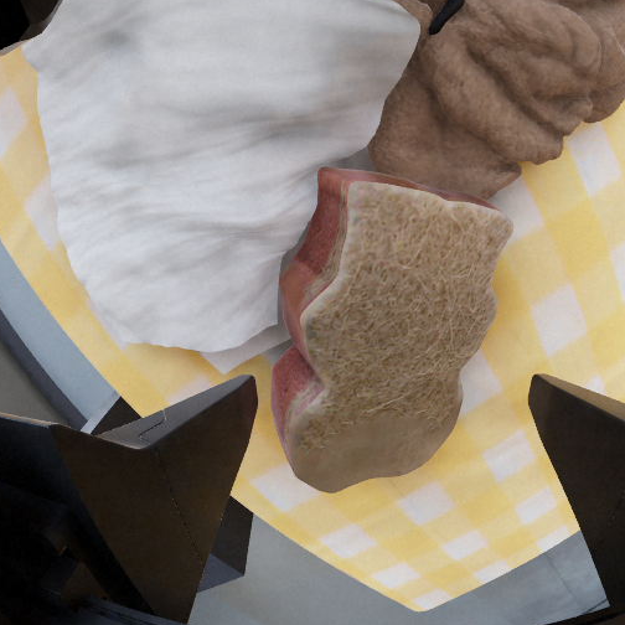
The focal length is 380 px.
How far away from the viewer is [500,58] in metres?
0.081

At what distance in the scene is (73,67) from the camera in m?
0.082

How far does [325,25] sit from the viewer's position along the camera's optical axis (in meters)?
0.065

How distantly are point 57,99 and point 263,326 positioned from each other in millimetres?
107

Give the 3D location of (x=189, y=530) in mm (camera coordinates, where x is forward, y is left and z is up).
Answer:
(69, 28, -46)

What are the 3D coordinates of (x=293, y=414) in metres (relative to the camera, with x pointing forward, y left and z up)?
(0.115, 0.006, -0.032)

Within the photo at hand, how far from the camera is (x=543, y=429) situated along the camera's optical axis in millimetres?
88

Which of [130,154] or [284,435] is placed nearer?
[130,154]

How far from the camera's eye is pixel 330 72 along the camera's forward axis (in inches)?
3.03

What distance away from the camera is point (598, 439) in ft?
0.210

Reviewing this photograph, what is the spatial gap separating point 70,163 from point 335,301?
9.9 cm

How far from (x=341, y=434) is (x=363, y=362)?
0.028 meters

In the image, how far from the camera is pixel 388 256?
9.9 centimetres

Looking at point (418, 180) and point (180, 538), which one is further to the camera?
point (418, 180)

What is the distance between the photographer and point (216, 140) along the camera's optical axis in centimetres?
9.8

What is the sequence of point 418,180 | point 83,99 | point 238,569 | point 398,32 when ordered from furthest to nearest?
1. point 238,569
2. point 418,180
3. point 83,99
4. point 398,32

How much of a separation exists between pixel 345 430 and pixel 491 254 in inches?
3.01
